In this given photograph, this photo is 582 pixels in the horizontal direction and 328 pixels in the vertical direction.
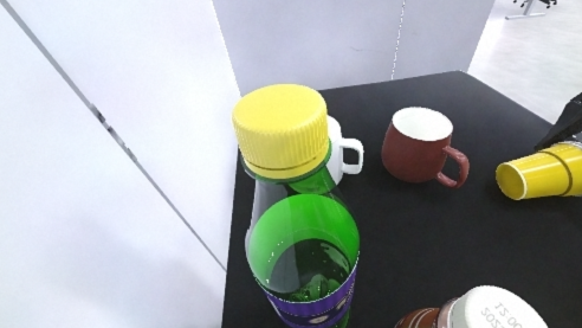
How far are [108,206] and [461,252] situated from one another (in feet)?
1.085

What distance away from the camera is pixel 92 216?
0.429 ft

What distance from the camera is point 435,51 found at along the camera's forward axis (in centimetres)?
55.5

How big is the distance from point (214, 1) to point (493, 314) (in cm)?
55.9

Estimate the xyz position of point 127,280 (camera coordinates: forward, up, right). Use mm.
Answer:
(147, -62, -87)

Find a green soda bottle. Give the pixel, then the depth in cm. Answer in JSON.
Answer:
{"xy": [285, 253], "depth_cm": 9.7}

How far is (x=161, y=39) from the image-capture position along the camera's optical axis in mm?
222

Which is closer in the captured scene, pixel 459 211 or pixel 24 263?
pixel 24 263

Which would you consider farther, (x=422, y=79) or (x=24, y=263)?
(x=422, y=79)

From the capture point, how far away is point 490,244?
0.254 meters

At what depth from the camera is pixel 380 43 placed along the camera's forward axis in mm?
525

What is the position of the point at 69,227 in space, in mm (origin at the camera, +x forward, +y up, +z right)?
(119, -27, -94)

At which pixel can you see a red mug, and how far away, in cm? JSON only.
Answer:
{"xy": [403, 147], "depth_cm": 29.0}

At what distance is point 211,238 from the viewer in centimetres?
26.6

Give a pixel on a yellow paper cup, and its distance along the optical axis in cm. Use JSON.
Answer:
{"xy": [573, 179], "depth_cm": 23.7}

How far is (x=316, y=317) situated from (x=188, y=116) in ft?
0.713

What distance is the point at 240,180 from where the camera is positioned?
15.37 inches

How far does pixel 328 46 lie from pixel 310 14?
0.080m

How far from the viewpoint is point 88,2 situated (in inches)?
5.66

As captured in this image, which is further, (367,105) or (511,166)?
(367,105)
